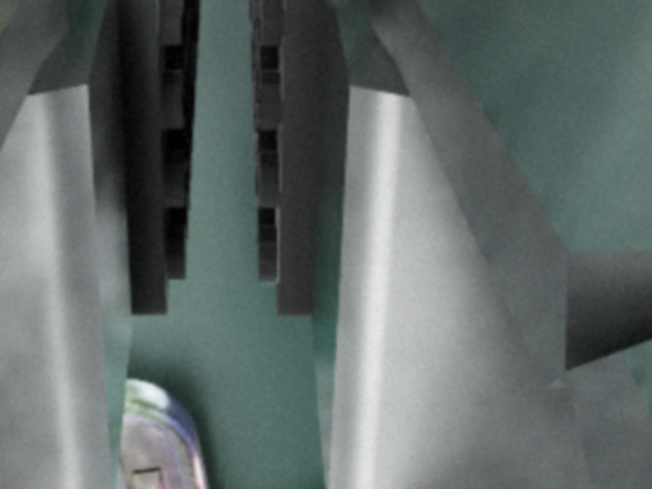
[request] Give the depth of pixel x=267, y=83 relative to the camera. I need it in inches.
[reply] 2.6 in
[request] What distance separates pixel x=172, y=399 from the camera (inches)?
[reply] 7.4 in
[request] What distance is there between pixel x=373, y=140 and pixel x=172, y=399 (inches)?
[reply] 5.6 in
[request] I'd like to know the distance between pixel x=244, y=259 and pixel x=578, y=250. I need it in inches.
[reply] 6.0 in
